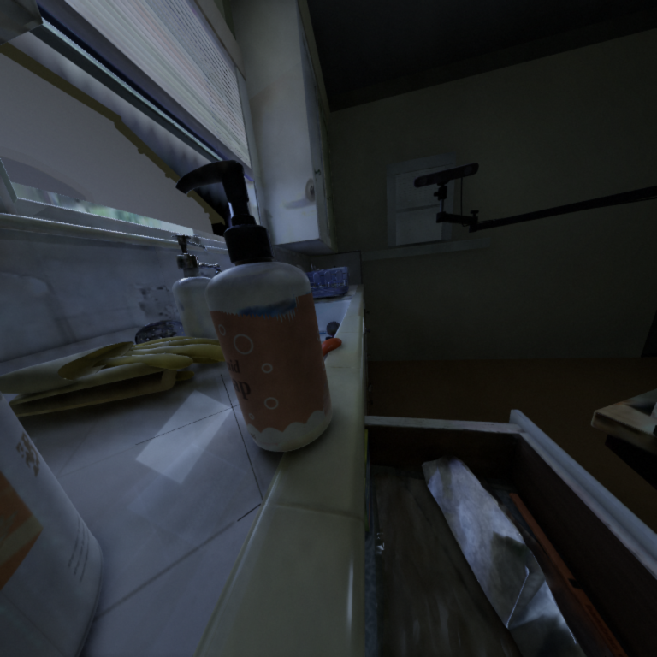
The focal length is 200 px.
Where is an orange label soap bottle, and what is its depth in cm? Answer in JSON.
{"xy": [287, 396], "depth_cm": 11.9}
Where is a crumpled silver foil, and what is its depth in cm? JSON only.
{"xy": [468, 510], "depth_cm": 23.7}
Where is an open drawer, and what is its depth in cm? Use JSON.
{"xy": [552, 487], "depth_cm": 21.9}
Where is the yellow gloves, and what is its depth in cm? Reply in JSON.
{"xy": [129, 371], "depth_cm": 19.9}
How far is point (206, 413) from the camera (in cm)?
18.7
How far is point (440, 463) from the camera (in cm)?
29.0
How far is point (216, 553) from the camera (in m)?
0.09
